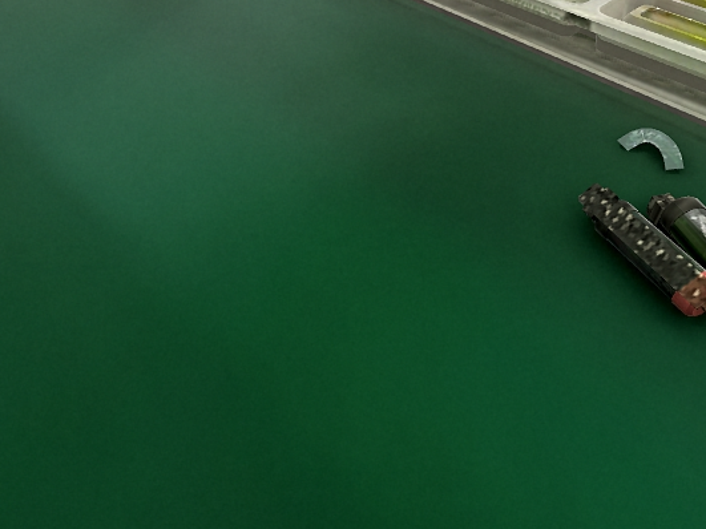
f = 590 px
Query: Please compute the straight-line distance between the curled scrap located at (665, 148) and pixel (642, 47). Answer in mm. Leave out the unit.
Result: 72
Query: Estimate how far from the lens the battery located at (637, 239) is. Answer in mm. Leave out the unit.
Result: 238
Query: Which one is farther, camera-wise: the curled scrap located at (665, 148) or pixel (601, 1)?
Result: pixel (601, 1)
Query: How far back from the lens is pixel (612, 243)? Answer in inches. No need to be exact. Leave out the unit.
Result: 10
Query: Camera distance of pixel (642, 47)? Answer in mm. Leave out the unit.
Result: 329
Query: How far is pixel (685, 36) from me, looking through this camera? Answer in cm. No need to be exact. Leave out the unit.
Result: 33
